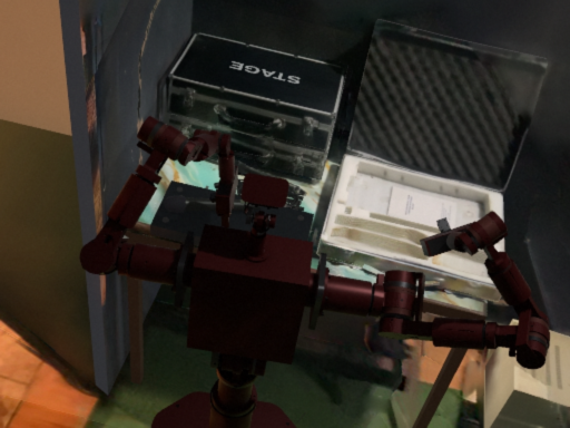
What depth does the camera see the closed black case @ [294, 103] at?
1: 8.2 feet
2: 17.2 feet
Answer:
1
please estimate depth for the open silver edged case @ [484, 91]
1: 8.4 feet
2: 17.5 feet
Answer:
1
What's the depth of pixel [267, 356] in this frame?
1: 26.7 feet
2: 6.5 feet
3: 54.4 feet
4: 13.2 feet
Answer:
2
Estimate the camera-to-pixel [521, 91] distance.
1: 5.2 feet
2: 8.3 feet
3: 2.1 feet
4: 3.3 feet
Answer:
2
